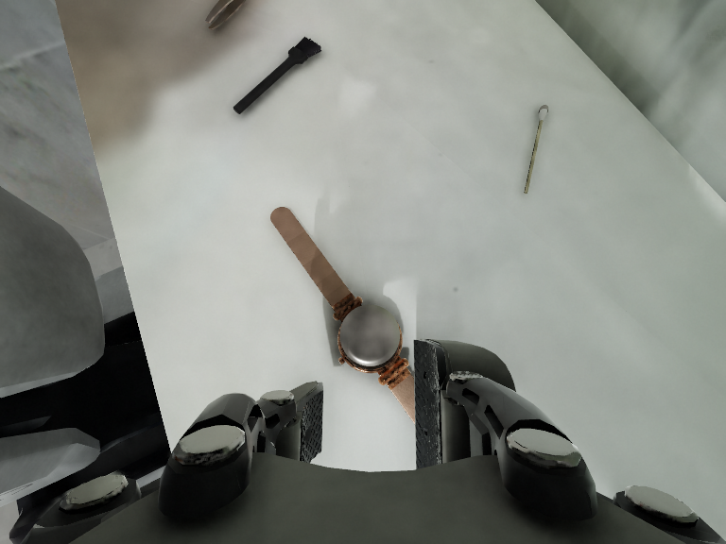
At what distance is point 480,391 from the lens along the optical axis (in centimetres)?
5.6

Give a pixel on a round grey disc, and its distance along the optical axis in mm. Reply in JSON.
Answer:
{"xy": [378, 329], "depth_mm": 133}

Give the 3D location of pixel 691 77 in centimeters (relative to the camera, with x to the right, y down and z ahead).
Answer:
(19.7, -11.7, 16.1)

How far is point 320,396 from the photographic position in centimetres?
9.6

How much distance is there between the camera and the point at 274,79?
18.3 cm

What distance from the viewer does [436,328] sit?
143 millimetres

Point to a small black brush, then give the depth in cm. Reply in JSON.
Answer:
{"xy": [304, 53], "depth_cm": 18.8}

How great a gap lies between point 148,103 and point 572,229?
285 millimetres

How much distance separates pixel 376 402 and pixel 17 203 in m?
0.281

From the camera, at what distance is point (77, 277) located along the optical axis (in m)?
0.212

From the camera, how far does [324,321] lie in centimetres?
14.3

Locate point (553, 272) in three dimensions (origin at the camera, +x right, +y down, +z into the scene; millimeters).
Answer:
(107, 0, 151)

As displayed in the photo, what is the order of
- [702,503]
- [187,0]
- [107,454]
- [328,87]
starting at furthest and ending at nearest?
[107,454], [187,0], [328,87], [702,503]

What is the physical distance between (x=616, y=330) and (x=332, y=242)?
16.1cm

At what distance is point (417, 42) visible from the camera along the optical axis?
0.197 metres

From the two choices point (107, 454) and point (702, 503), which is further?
point (107, 454)

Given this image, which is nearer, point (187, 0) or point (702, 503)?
point (702, 503)

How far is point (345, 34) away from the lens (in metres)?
0.200

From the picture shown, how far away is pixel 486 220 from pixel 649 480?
0.145 meters

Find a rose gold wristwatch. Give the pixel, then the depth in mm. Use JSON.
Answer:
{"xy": [319, 268], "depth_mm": 149}
